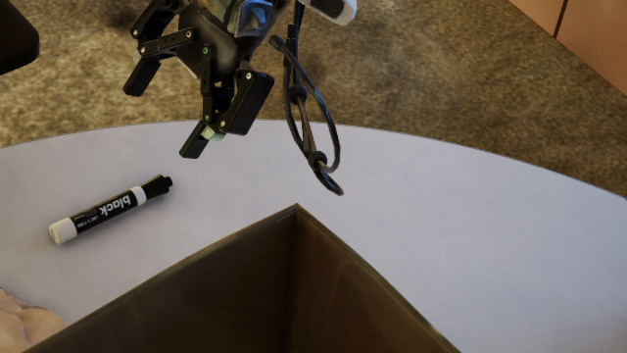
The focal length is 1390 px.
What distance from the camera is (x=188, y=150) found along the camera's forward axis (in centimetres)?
120.3

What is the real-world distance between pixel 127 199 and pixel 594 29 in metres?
1.47

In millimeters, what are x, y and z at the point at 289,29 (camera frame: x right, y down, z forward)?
(-20, -122, 1163)

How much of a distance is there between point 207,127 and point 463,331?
0.29 m

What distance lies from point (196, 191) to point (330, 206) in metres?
0.13

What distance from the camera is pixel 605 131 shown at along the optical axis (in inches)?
97.09

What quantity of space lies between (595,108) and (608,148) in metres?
0.10

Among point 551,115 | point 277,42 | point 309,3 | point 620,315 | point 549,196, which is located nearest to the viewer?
point 277,42

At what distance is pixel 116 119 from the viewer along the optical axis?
7.732 feet

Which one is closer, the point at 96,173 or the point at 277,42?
the point at 277,42

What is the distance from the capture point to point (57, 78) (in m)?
2.41

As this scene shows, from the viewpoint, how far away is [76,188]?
1283mm

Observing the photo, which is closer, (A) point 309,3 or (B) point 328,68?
(A) point 309,3

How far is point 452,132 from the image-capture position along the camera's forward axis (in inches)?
95.36

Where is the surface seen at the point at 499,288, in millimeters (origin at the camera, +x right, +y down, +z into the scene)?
(168, 101, 1257)

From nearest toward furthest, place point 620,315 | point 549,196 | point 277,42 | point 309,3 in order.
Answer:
point 277,42 → point 309,3 → point 620,315 → point 549,196

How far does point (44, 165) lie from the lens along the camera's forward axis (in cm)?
129.8

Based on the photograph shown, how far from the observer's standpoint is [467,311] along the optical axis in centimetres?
123.5

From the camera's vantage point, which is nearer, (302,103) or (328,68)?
(302,103)

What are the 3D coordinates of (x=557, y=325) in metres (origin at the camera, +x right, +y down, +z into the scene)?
(0.217, 0.132, 1.236)

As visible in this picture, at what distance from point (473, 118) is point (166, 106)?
539 millimetres

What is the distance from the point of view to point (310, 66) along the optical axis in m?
2.50

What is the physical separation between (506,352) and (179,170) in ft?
1.15
